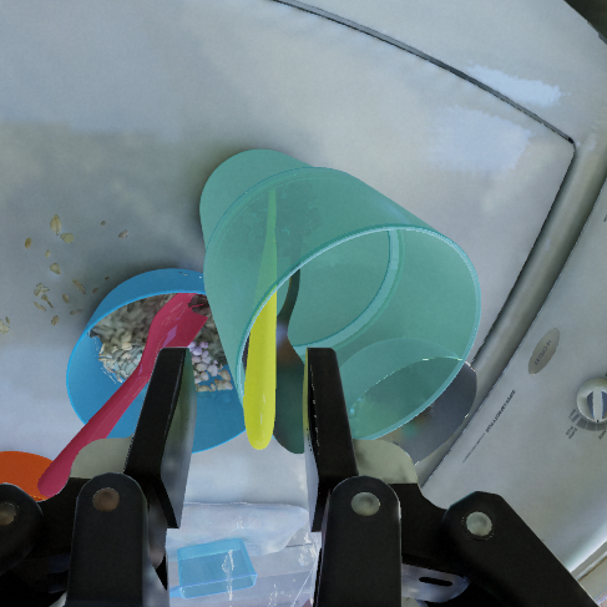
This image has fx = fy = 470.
The camera depth at the small washer knob at column 605, row 399 is 328mm.
The camera depth at point column 81, row 138 is 204mm.
The camera depth at the yellow utensil at column 266, row 404 is 107mm.
The camera depth at point column 264, row 484 is 398mm.
The camera depth at point column 95, row 89 is 194mm.
The camera depth at point column 415, row 121 is 262mm.
